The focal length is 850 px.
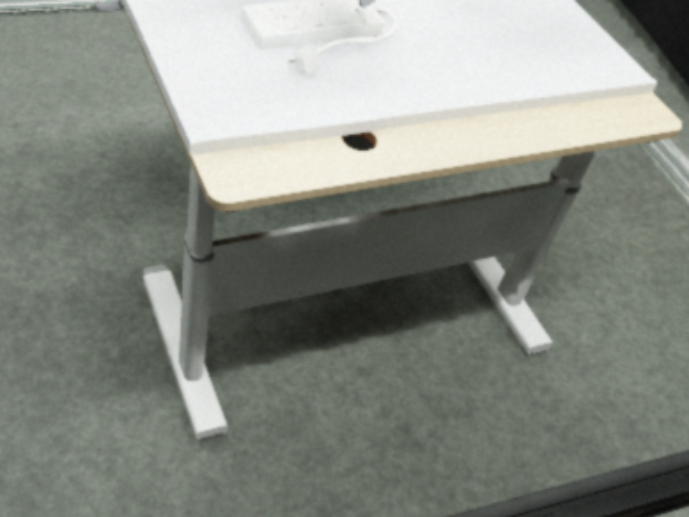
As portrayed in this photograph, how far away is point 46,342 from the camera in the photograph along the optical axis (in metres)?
1.641

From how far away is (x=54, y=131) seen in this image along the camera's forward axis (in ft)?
6.739

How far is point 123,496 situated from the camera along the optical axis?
4.778 feet

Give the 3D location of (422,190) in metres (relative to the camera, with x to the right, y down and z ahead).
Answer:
(0.193, -0.169, 2.141)

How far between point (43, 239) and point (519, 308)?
104.3 centimetres

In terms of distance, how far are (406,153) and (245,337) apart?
657 millimetres

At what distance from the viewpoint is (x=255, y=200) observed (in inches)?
44.18

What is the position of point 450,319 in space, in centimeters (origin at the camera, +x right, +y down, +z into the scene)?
(23.0, 13.4, 186.6)

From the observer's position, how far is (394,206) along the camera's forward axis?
2083 millimetres

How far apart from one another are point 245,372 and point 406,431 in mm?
335

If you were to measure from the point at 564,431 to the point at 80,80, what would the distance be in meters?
1.470

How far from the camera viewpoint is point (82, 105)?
2.139 m

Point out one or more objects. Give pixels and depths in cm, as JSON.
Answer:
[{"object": "white power strip", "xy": [330, 9], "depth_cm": 138.4}]

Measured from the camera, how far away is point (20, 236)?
5.945 ft

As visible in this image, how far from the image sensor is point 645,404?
1.801 m
